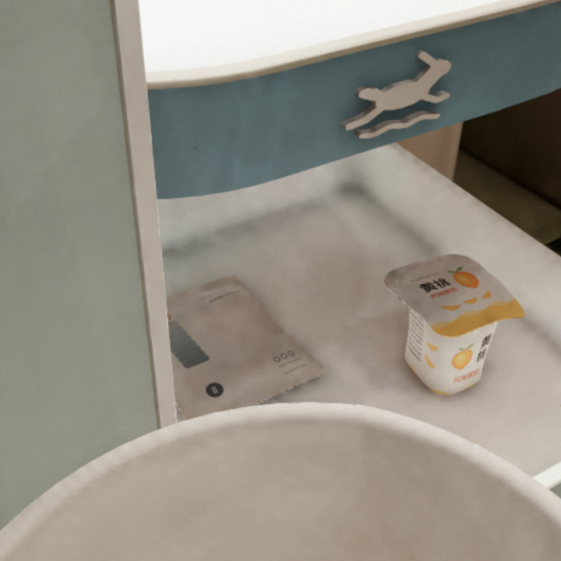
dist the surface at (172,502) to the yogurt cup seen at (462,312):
40.8 cm
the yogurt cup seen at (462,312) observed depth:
48.6 cm
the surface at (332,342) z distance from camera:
55.7 cm
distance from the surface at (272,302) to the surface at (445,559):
49.1 cm
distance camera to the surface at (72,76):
12.9 cm
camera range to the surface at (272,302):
58.9 cm
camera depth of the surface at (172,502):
9.5 cm
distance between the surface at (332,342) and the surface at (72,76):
43.9 cm
